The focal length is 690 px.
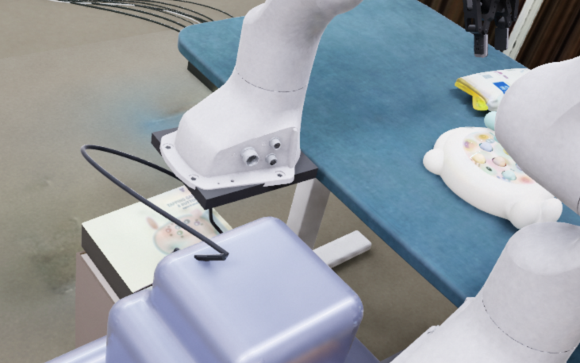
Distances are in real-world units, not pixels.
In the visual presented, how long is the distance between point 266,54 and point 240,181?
193 mm

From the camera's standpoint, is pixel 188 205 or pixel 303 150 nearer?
pixel 303 150

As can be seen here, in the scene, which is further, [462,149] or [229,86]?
[462,149]

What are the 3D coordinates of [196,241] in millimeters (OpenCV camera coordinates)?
(-181, 115, 1337)

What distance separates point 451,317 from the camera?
0.78 metres

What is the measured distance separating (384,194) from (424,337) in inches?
11.87

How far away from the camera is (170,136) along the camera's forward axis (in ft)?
3.51

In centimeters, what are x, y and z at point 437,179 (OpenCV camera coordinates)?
(24.8, -0.4, 115.9)

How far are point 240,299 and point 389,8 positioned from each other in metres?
1.07

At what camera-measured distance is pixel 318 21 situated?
0.89 m

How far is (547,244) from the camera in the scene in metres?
0.66

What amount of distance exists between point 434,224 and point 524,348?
1.260ft

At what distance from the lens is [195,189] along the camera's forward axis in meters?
0.99

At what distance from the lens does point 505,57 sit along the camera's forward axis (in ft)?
5.24

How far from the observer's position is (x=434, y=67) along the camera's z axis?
148.2 centimetres

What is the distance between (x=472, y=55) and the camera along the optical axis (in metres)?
1.57

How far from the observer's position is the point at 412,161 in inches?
46.66

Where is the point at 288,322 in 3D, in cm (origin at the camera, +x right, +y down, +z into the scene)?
(-0.2, 16.6, 81.4)

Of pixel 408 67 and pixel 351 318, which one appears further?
pixel 408 67

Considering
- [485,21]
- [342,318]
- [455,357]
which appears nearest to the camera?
[455,357]

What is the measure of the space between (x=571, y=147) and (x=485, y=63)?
100.8 cm

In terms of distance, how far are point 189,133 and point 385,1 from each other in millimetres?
886

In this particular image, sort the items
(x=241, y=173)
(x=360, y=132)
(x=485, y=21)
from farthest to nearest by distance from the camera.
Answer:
(x=360, y=132) → (x=485, y=21) → (x=241, y=173)
